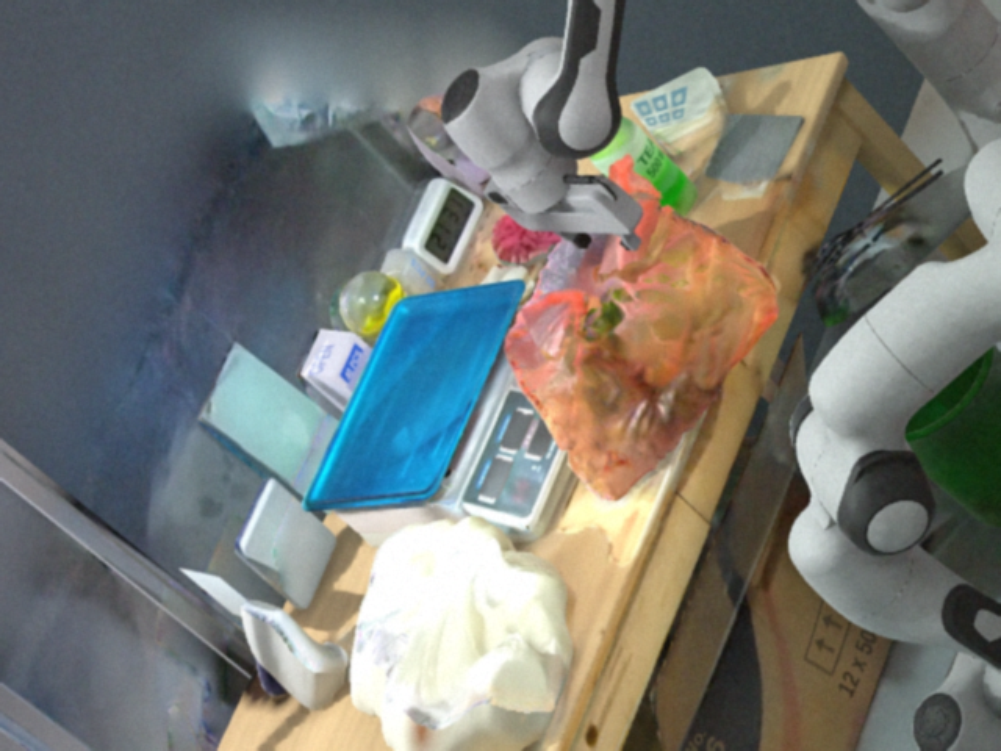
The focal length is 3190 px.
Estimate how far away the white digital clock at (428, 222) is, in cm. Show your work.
True span ≈ 9.5 cm
Edge pixels: (406, 211), (468, 242)
Span in pixels = sqrt((468 - 406)^2 + (242 - 211)^2) = 69 px
Distance = focal length * true span / span in pixels = 3190 * 9.5 / 69 = 439.2 cm
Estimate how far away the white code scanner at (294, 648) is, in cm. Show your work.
True span ≈ 16.0 cm
Edge pixels: (244, 601), (336, 689)
Span in pixels = sqrt((336 - 244)^2 + (689 - 601)^2) = 127 px
Distance = focal length * true span / span in pixels = 3190 * 16.0 / 127 = 401.9 cm
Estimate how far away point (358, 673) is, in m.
3.780
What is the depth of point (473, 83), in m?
3.685
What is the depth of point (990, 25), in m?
3.811
